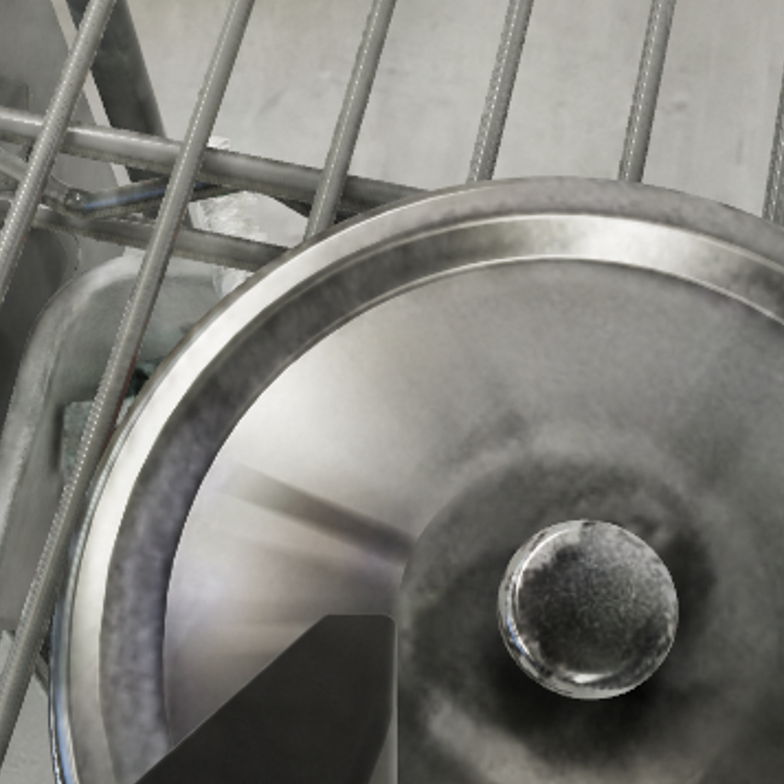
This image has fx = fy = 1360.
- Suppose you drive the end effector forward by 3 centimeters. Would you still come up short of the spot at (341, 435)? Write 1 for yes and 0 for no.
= 1
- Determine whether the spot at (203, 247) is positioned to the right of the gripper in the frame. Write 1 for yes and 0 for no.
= 0
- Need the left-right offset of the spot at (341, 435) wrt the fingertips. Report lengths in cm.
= 2.4 left
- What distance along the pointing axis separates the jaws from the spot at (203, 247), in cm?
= 13.7
